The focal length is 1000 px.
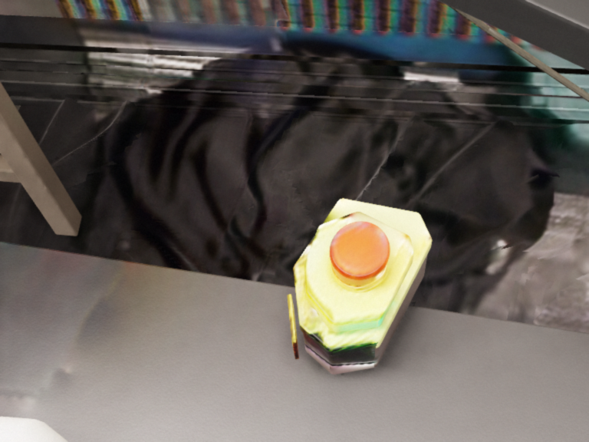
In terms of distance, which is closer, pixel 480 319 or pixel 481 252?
pixel 480 319

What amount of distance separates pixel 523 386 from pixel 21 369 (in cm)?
37.2

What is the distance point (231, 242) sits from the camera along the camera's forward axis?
1.711 metres

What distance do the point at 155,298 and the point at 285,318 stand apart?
102 mm

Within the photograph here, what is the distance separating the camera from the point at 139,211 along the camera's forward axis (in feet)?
5.715

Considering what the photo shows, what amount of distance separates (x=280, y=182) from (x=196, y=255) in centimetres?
19.1

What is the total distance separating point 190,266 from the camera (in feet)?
5.491

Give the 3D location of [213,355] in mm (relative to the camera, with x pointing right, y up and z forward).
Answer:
(-60, -100, 744)

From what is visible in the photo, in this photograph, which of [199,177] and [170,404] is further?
[199,177]

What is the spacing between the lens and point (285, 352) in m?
0.742

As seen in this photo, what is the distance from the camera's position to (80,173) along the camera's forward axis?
70.09 inches

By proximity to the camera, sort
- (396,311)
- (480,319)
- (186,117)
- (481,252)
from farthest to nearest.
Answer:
(186,117) > (481,252) > (480,319) > (396,311)

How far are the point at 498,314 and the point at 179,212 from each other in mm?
572

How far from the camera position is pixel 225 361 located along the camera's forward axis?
742 millimetres

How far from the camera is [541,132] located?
5.739 ft

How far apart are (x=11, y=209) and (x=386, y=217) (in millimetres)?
1172

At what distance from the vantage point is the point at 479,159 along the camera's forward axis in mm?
1723

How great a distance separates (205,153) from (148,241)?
8.10 inches

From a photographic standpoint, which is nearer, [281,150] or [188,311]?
[188,311]

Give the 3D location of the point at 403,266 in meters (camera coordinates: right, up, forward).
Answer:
(0.074, -0.031, 0.680)

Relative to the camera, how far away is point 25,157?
147.7 centimetres

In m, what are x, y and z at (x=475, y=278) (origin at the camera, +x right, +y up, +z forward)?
(0.299, -0.094, 1.644)

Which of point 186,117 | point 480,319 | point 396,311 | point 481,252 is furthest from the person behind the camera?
point 186,117
